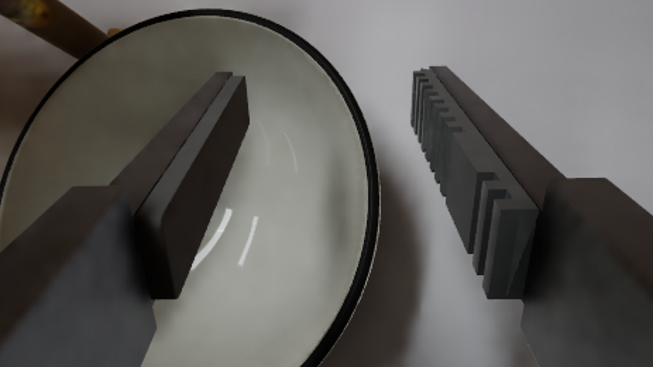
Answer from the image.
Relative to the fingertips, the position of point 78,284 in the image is lower.
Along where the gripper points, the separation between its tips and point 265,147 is 58 millimetres.
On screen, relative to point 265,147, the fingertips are higher.
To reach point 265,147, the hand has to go left.
